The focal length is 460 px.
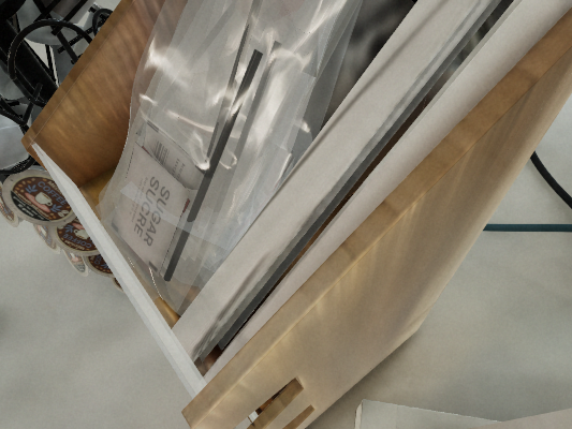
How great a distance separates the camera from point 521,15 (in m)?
0.138

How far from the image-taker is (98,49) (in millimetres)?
218

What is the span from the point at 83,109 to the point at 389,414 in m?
0.305

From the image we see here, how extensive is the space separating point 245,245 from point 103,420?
1.245 feet

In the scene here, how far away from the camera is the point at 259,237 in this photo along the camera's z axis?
0.625 feet

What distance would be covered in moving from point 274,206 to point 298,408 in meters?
0.183

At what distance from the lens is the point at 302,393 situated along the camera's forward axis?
0.270m

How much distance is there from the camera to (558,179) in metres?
0.553

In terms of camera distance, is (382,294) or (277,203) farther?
(382,294)

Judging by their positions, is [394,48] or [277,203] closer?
[394,48]

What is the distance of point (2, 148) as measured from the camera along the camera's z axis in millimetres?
318

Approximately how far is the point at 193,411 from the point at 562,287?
1.537 ft

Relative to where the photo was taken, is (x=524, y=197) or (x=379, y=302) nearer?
(x=379, y=302)

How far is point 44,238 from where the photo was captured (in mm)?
423

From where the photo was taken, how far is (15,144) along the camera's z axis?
0.324 metres

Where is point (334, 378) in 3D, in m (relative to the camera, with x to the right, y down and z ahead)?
(0.034, 0.113, 0.316)

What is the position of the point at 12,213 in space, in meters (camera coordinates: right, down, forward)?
(-0.210, 0.000, 0.358)
